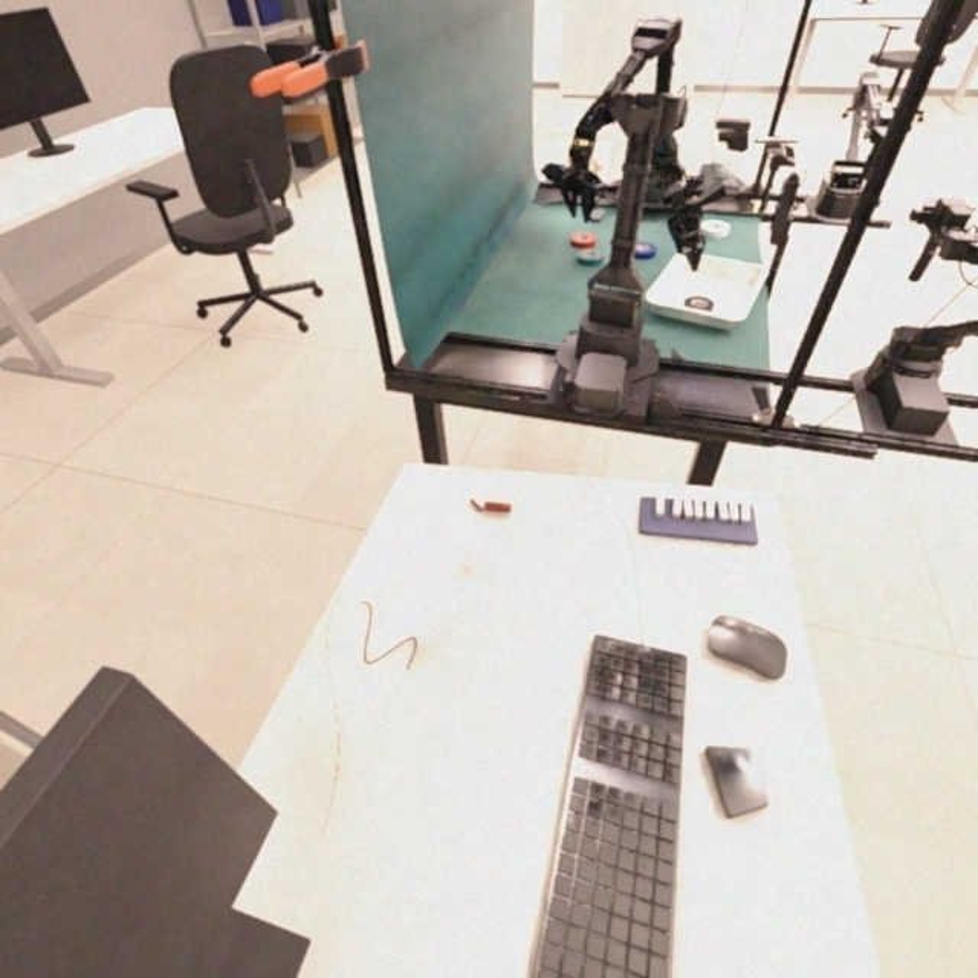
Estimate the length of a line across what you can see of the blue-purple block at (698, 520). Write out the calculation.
Actual size ≈ 17.9 cm
Endpoints: (638, 516), (756, 525)
Apparent size = sqrt((756 - 638)^2 + (525 - 516)^2) = 118 px
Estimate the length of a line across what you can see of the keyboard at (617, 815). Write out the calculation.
Actual size ≈ 12.1 cm
Endpoints: (562, 805), (679, 826)
Apparent size = sqrt((679 - 562)^2 + (826 - 805)^2) = 119 px
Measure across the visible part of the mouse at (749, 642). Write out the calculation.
Actual size ≈ 5.9 cm
Endpoints: (740, 666), (757, 625)
Apparent size = sqrt((757 - 740)^2 + (666 - 625)^2) = 44 px
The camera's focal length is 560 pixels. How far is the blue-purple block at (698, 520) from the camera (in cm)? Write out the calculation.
Depth = focal length * actual size / apparent size = 560 * 17.9 / 118 = 84.9 cm
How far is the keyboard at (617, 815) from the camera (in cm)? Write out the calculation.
Depth = focal length * actual size / apparent size = 560 * 12.1 / 119 = 56.9 cm
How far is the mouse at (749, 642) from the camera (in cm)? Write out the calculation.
Depth = focal length * actual size / apparent size = 560 * 5.9 / 44 = 75.1 cm
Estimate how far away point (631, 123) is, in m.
0.890
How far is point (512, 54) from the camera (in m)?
1.504
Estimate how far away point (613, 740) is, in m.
0.653
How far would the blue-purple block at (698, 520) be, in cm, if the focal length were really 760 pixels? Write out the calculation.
Depth = focal length * actual size / apparent size = 760 * 17.9 / 118 = 115.3 cm
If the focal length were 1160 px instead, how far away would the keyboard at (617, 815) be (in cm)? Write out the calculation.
Depth = focal length * actual size / apparent size = 1160 * 12.1 / 119 = 117.9 cm
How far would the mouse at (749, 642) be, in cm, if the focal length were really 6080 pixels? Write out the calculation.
Depth = focal length * actual size / apparent size = 6080 * 5.9 / 44 = 815.3 cm
